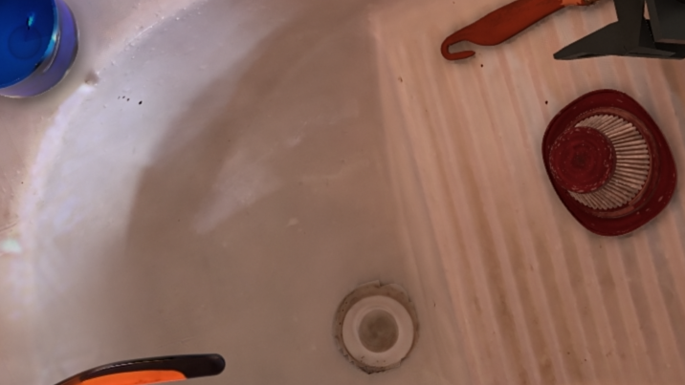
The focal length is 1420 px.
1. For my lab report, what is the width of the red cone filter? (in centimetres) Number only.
9.3
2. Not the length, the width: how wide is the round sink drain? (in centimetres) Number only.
7.2
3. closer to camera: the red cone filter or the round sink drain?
red cone filter
